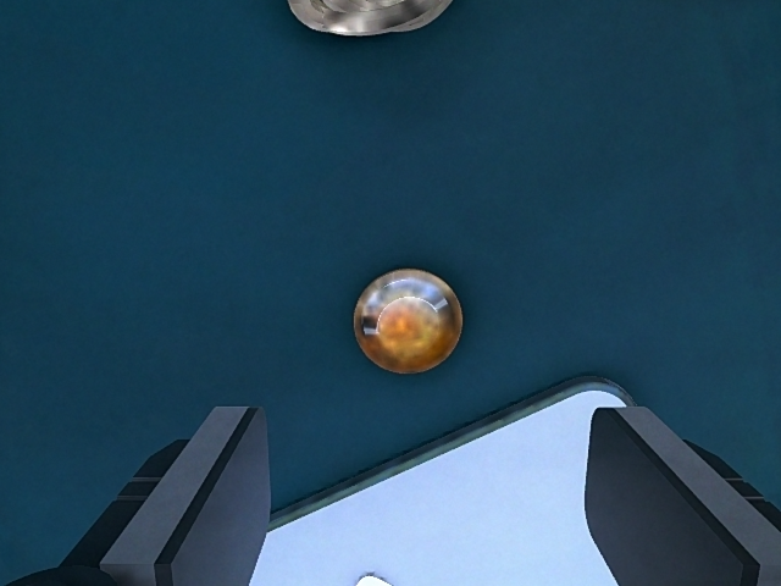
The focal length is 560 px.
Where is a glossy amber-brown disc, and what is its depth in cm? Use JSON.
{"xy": [403, 337], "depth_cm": 15.2}
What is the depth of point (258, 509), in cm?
8.4
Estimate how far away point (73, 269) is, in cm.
15.6
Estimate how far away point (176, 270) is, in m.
0.156
